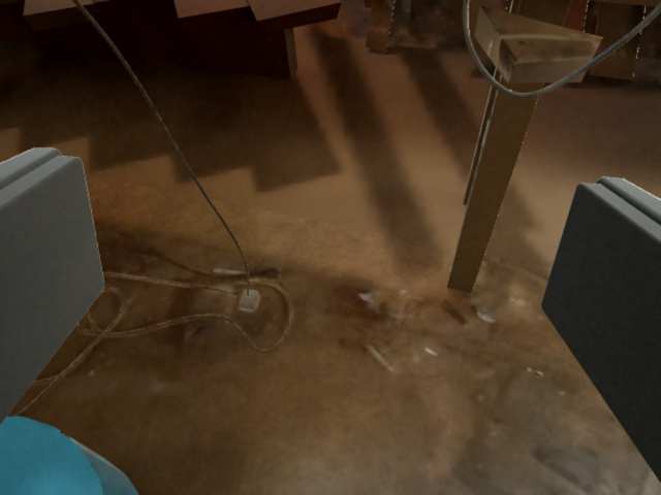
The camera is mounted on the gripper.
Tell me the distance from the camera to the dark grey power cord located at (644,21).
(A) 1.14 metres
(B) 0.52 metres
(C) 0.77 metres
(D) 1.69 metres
(B) 0.52 metres

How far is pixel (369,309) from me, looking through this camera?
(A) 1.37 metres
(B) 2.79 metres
(A) 1.37 metres

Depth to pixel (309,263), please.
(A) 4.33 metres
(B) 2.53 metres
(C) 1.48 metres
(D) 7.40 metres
(C) 1.48 metres

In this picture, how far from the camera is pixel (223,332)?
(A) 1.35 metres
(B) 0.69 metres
(A) 1.35 metres

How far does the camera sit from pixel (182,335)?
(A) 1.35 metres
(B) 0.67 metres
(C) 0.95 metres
(A) 1.35 metres

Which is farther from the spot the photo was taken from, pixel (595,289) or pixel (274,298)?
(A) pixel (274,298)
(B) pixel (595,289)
(A) pixel (274,298)

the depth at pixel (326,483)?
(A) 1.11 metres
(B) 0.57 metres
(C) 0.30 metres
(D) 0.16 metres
(A) 1.11 metres

